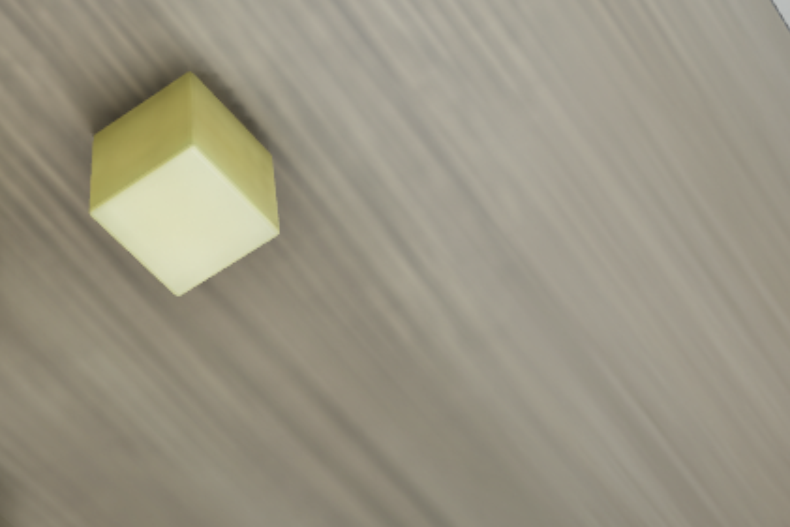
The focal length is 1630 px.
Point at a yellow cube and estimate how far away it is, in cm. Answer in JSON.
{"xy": [143, 175], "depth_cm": 33.0}
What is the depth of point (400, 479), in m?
0.417
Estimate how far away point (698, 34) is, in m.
0.347
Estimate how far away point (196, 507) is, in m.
0.421
